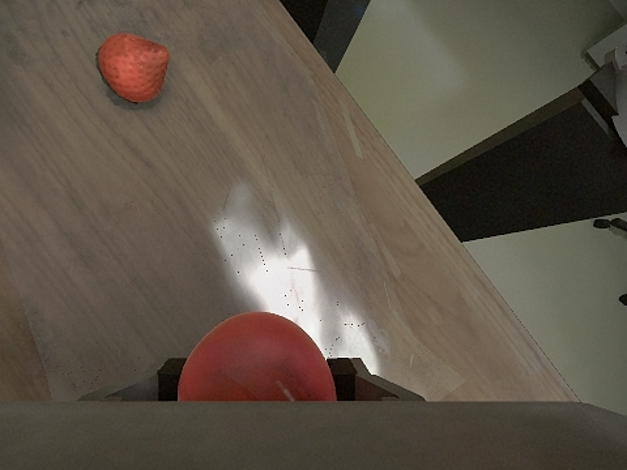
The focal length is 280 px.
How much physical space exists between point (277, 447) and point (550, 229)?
1815 mm

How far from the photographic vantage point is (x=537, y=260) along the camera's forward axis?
1442 mm

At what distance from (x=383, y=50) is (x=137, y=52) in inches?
59.80

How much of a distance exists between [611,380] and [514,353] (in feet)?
5.644

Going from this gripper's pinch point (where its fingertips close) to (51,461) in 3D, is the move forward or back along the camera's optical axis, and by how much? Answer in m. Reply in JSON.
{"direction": "back", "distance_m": 0.075}

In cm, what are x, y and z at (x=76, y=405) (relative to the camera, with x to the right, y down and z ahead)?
(-6.2, 4.4, 6.6)

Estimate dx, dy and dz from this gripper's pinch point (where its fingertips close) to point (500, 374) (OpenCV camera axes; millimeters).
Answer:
(176, 53, 131)

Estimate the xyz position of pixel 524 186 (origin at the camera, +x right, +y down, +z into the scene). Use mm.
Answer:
(293, -70, 447)

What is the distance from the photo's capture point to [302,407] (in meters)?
0.073

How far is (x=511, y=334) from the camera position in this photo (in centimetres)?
26.5

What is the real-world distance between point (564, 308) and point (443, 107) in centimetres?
107.3

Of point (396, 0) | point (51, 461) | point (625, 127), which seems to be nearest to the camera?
point (51, 461)

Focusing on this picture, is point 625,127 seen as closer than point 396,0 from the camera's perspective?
Yes

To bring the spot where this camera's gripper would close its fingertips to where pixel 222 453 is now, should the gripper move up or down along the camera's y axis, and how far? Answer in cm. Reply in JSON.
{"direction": "up", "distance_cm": 1.7}

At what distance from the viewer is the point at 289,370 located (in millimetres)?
91

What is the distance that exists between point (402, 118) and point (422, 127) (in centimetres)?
10.3

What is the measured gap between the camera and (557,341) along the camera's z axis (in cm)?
139.2

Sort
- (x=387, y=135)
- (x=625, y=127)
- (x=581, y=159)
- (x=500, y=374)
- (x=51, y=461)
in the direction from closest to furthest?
(x=51, y=461) → (x=500, y=374) → (x=625, y=127) → (x=581, y=159) → (x=387, y=135)

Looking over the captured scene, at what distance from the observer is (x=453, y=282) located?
258 mm

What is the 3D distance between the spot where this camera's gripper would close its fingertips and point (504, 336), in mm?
231

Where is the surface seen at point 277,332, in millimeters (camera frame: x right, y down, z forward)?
(-14, 35, 101)

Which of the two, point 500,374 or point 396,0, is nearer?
point 500,374

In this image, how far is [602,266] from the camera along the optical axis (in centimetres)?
154.5

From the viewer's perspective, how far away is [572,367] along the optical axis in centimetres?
139.0

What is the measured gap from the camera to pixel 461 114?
4.833 ft

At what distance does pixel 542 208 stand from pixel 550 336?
126.5cm

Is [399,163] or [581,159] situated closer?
[399,163]
